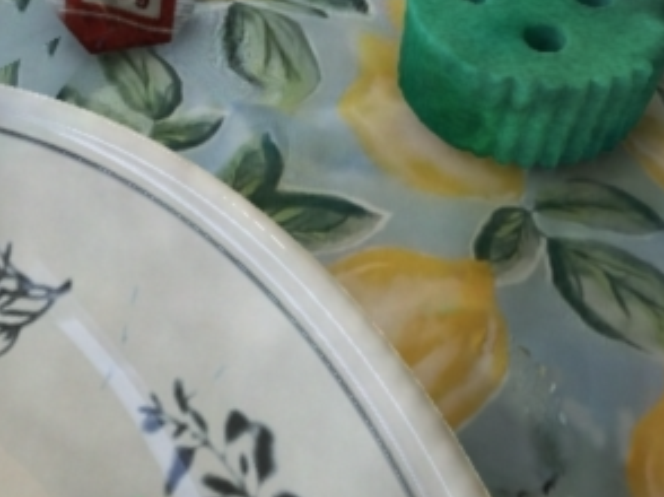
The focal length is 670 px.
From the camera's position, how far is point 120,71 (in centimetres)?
28.1

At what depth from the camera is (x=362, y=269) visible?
239 mm

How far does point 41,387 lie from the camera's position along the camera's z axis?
0.577 feet

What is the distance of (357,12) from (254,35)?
5.0 cm

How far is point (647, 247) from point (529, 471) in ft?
0.325

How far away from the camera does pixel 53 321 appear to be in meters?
0.179

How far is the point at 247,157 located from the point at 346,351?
0.452 feet

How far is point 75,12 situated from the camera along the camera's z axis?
27.2 cm

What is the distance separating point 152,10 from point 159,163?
155mm

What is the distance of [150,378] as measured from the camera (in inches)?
6.72

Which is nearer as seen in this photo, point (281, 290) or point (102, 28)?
point (281, 290)

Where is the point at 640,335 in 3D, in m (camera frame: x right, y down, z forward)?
(0.094, 0.028, 0.240)

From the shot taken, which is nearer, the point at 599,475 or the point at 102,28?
the point at 599,475

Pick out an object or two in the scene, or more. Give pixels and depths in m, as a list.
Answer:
- green ribbed cylinder (536, 46): 0.276 m

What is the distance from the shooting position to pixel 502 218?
0.262 metres

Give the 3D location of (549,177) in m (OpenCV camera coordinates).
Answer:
(0.077, -0.026, 0.277)

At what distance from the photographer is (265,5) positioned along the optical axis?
0.319 metres
